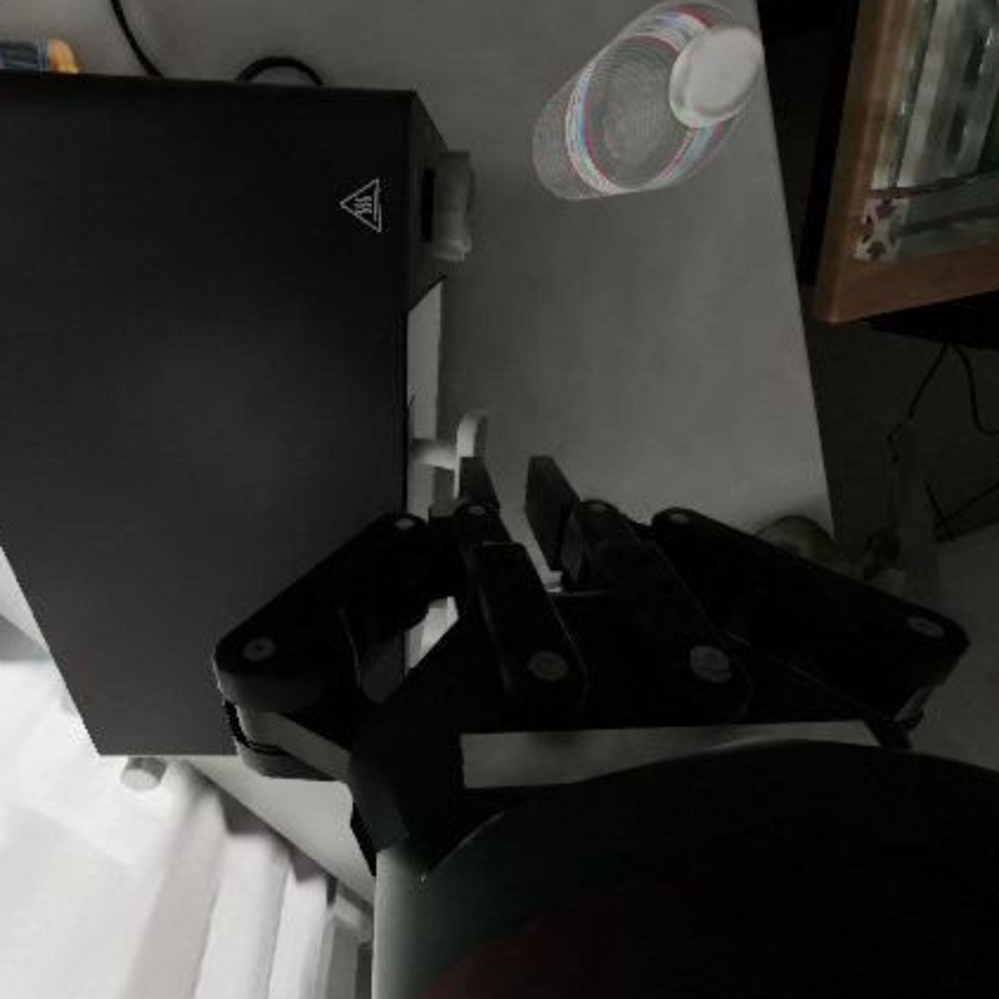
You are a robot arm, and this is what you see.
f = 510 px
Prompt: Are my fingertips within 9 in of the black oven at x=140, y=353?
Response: Yes

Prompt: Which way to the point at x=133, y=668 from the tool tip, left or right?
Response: Left

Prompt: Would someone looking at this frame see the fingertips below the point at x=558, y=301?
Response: Yes

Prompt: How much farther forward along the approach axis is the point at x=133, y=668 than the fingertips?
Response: ~6.8 cm

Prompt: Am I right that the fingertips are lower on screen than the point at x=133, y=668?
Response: No

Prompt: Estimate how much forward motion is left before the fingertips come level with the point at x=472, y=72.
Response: ~26.0 cm

